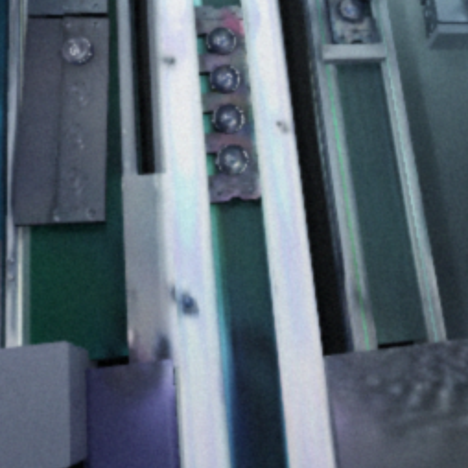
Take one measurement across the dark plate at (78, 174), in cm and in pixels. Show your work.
True size: about 10.2 cm
Edge pixels: (20, 120), (108, 123)
Size in pixels = sqrt((108 - 20)^2 + (123 - 120)^2) = 88 px
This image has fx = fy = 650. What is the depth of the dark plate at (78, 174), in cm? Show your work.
Depth = focal length * true size / size in pixels = 650 * 10.2 / 88 = 75.3 cm
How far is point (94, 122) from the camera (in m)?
0.785
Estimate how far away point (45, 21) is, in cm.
81.9
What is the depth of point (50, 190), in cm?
75.6
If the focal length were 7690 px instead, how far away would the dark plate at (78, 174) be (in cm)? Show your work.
Depth = focal length * true size / size in pixels = 7690 * 10.2 / 88 = 891.3 cm
